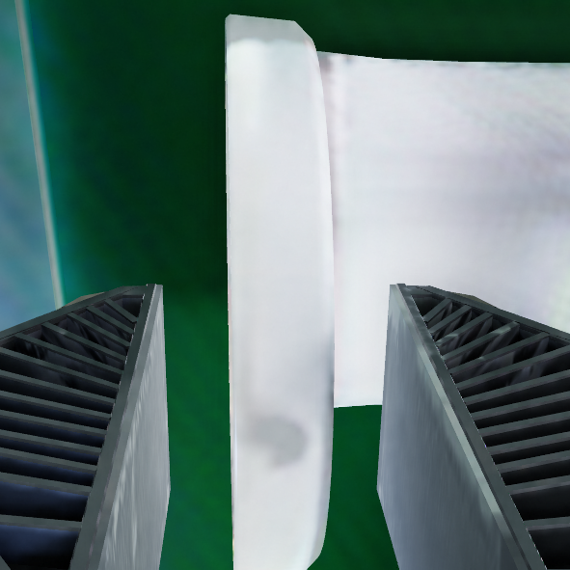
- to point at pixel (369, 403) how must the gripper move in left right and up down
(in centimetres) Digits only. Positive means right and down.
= (1.6, 1.6)
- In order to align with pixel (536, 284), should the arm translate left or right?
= right
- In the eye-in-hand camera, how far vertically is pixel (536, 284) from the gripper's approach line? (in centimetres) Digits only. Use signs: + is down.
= -0.5
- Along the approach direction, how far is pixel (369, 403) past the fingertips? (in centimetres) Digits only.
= 3.4
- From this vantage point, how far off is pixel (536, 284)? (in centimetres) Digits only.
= 14.8
